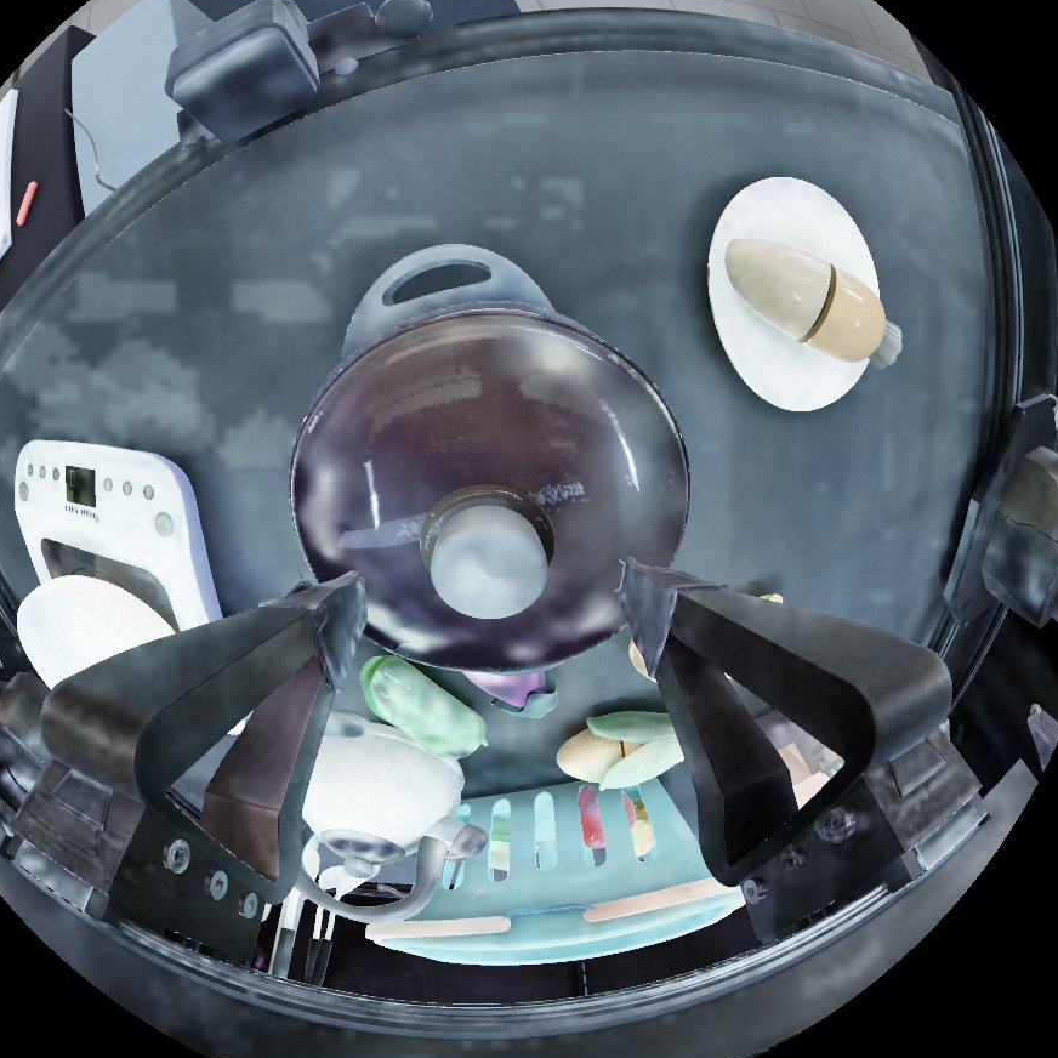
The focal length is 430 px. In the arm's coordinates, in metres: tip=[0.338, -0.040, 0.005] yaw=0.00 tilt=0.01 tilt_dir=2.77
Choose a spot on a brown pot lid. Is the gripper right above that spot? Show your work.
Brown pot lid: pixel (472, 434)
Going straight down, the gripper lands at: (492, 566)
Gap right in the image ≈ -0.005 m
Gap up in the image ≈ 0.034 m
Image right, in the arm's axes = (cos(yaw), sin(yaw)) = (cos(0.00), sin(0.00)) = (1.000, 0.000)
Image up, in the arm's axes = (-sin(yaw), cos(yaw)) = (0.000, 1.000)
Move = gap right * image right + gap up * image up = -0.005 * (1.000, 0.000) + 0.034 * (0.000, 1.000) = (-0.005, 0.034) m
Target = tip + move = (0.338, -0.040) + (-0.005, 0.034) = (0.333, -0.006) m
Distance to move = sqrt((-0.005)^2 + 0.034^2) = 0.034 m
Lined up (within 0.02 m)? 0.034 >= 0.02, so no
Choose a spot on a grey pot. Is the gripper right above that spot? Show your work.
Grey pot: pixel (359, 335)
Going straight down, the gripper lands at: (492, 566)
Gap right in the image ≈ -0.036 m
Gap up in the image ≈ 0.057 m
Image right, in the arm's axes = (cos(yaw), sin(yaw)) = (cos(0.00), sin(0.00)) = (1.000, 0.000)
Image up, in the arm's axes = (-sin(yaw), cos(yaw)) = (0.000, 1.000)
Move = gap right * image right + gap up * image up = -0.036 * (1.000, 0.000) + 0.057 * (0.000, 1.000) = (-0.036, 0.057) m
Target = tip + move = (0.338, -0.040) + (-0.036, 0.057) = (0.302, 0.017) m
Distance to move = sqrt((-0.036)^2 + 0.057^2) = 0.067 m
Lined up (within 0.02 m)? 0.067 >= 0.02, so no
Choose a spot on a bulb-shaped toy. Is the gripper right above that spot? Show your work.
Bulb-shaped toy: pixel (801, 289)
Going straight down, the gripper lands at: (492, 566)
Gap right in the image ≈ 0.109 m
Gap up in the image ≈ 0.082 m
Image right, in the arm's axes = (cos(yaw), sin(yaw)) = (cos(0.00), sin(0.00)) = (1.000, 0.000)
Image up, in the arm's axes = (-sin(yaw), cos(yaw)) = (0.000, 1.000)
Move = gap right * image right + gap up * image up = 0.109 * (1.000, 0.000) + 0.082 * (0.000, 1.000) = (0.109, 0.082) m
Target = tip + move = (0.338, -0.040) + (0.109, 0.082) = (0.447, 0.042) m
Distance to move = sqrt(0.109^2 + 0.082^2) = 0.136 m
Lined up (within 0.02 m)? 0.136 >= 0.02, so no
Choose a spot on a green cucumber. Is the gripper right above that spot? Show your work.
Green cucumber: pixel (413, 690)
Going straight down, the gripper lands at: (492, 566)
Gap right in the image ≈ -0.037 m
Gap up in the image ≈ -0.103 m
Image right, in the arm's axes = (cos(yaw), sin(yaw)) = (cos(0.00), sin(0.00)) = (1.000, 0.000)
Image up, in the arm's axes = (-sin(yaw), cos(yaw)) = (0.000, 1.000)
Move = gap right * image right + gap up * image up = -0.037 * (1.000, 0.000) + (-0.103) * (0.000, 1.000) = (-0.037, -0.103) m
Target = tip + move = (0.338, -0.040) + (-0.037, -0.103) = (0.301, -0.143) m
Distance to move = sqrt((-0.037)^2 + (-0.103)^2) = 0.109 m
Lined up (within 0.02 m)? 0.109 >= 0.02, so no
